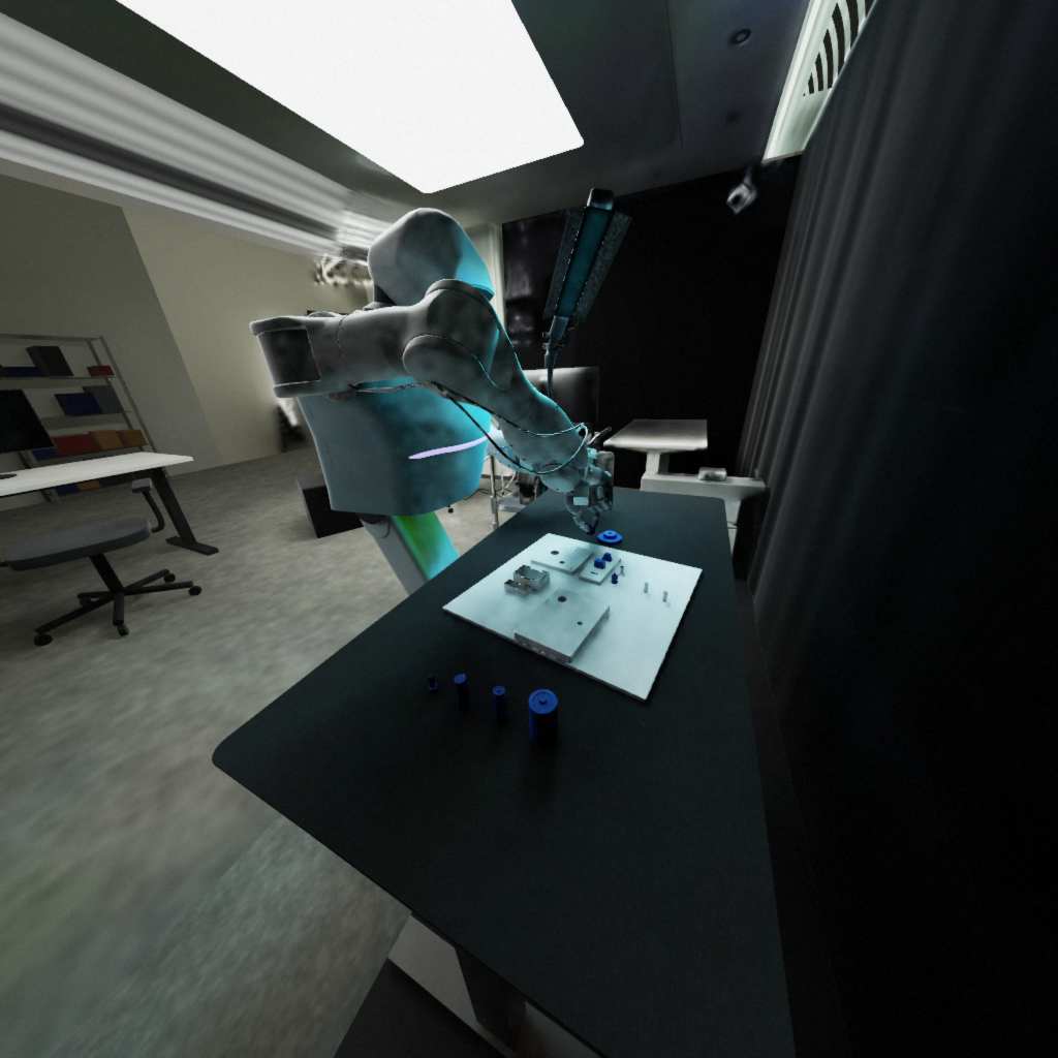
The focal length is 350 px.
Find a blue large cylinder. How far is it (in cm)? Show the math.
Pixel: (541, 710)
Endpoints: (542, 689), (542, 747)
Apparent size = 747 - 689 = 58 px
Actual size ≈ 6.6 cm
Distance from the camera = focal length * actual size / apparent size = 350 * 6.6 / 58 = 39.8 cm
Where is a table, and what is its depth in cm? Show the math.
Pixel: (656, 446)
Endpoints: (603, 445), (707, 445)
Apparent size = 707 - 603 = 104 px
Actual size ≈ 59.9 cm
Distance from the camera = focal length * actual size / apparent size = 350 * 59.9 / 104 = 201.6 cm
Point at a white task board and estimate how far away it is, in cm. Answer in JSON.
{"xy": [572, 620], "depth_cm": 58.7}
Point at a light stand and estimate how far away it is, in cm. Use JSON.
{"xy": [583, 283], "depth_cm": 85.3}
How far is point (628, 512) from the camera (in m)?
1.07
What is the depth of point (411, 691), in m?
0.49
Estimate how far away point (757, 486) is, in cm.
181.0
